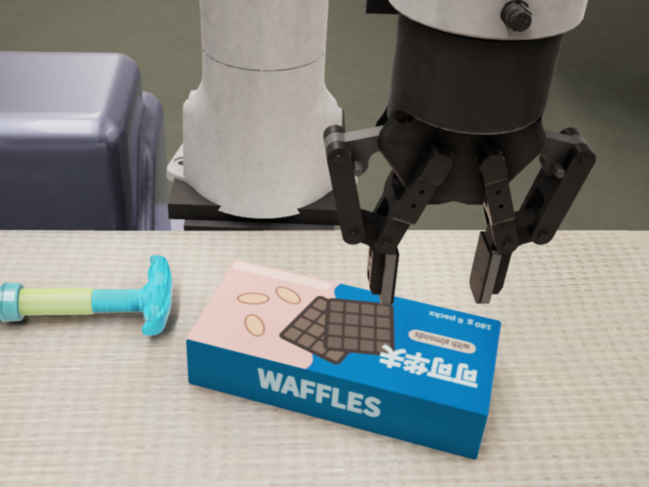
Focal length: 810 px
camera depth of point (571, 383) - 60.7cm
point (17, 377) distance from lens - 57.7cm
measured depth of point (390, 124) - 38.8cm
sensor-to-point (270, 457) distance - 53.5cm
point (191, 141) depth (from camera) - 74.3cm
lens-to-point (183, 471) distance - 52.2cm
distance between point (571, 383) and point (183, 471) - 29.1cm
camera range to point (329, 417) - 56.0cm
